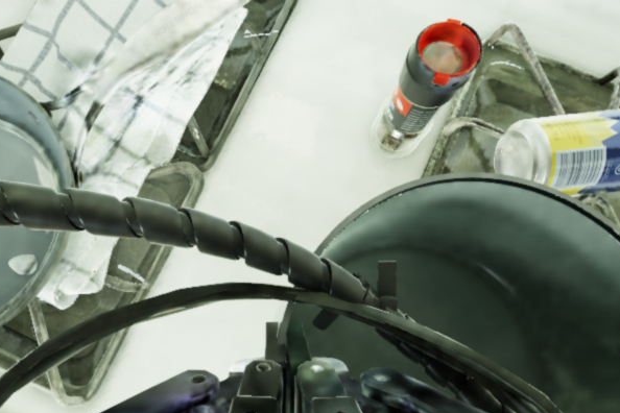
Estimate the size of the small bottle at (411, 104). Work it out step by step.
True size ≈ 11.7 cm
Edge pixels: (380, 152), (465, 24)
Size in the image = sqrt((465 - 380)^2 + (152 - 24)^2) = 154 px
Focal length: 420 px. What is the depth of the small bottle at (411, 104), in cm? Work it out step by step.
Distance = focal length * true size / size in the image = 420 * 11.7 / 154 = 31.9 cm
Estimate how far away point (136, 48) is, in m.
0.265
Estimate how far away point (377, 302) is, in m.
0.133
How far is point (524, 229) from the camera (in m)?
0.202
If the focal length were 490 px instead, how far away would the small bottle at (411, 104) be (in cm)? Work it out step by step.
Distance = focal length * true size / size in the image = 490 * 11.7 / 154 = 37.2 cm
